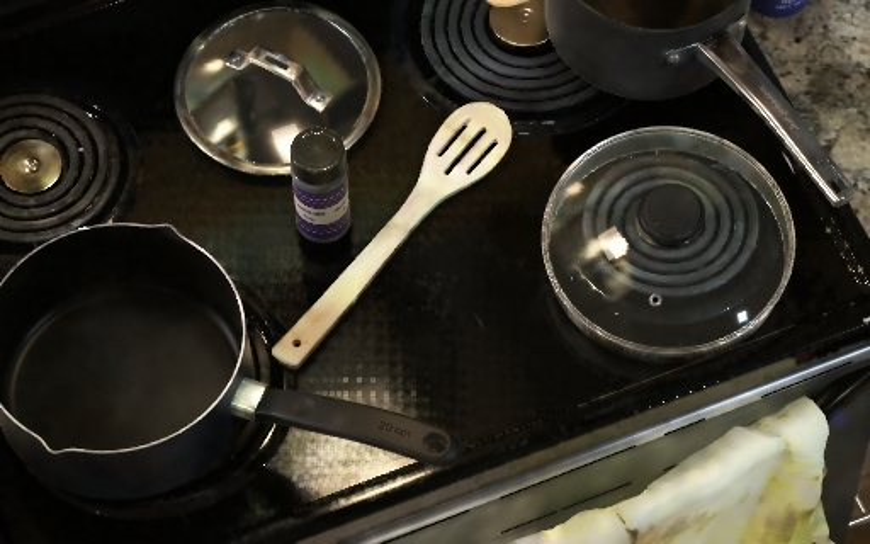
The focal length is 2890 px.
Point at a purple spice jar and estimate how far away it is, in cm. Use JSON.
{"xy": [332, 204], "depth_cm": 235.0}
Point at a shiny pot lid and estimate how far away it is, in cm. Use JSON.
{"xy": [242, 124], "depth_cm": 244.3}
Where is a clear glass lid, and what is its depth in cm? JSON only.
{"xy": [682, 277], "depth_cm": 231.6}
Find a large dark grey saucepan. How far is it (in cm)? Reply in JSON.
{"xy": [692, 50], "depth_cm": 238.1}
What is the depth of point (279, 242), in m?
2.402
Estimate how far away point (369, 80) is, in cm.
247.0
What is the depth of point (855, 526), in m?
2.869
